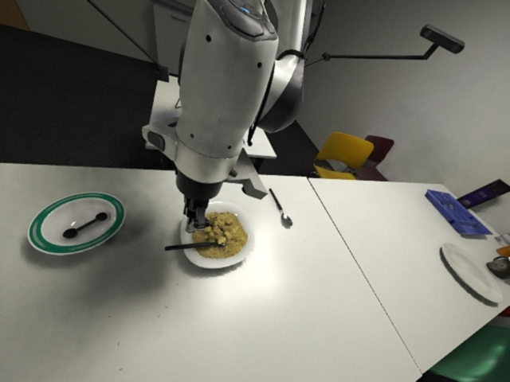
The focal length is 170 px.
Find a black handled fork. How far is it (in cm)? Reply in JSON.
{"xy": [167, 247], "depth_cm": 40.5}
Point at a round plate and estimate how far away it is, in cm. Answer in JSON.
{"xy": [478, 279], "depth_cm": 77.4}
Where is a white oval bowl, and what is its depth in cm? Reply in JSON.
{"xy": [219, 208], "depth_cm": 55.7}
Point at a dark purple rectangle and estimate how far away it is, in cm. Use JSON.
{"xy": [469, 198], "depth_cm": 124.8}
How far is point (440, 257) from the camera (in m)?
0.803
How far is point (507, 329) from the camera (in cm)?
72.1
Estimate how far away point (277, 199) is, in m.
0.711
